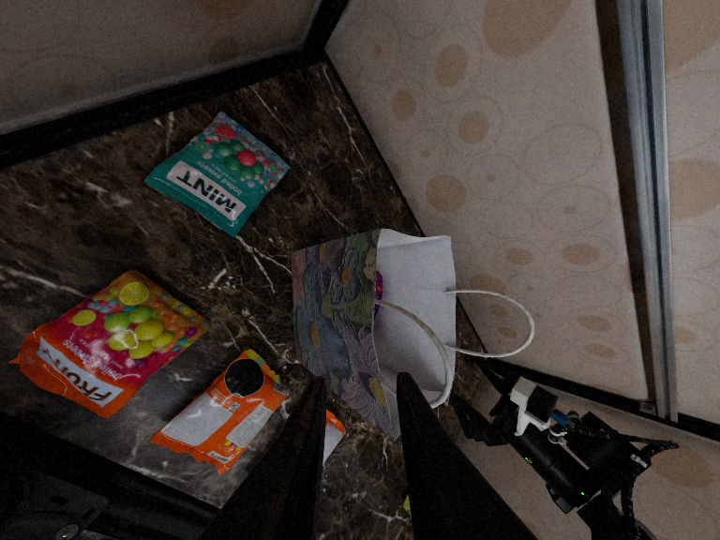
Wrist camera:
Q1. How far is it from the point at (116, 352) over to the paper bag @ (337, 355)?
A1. It comes to 26.2 cm.

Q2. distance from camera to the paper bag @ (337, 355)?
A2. That's 27.6 cm.

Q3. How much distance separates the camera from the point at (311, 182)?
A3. Roughly 45.2 cm.

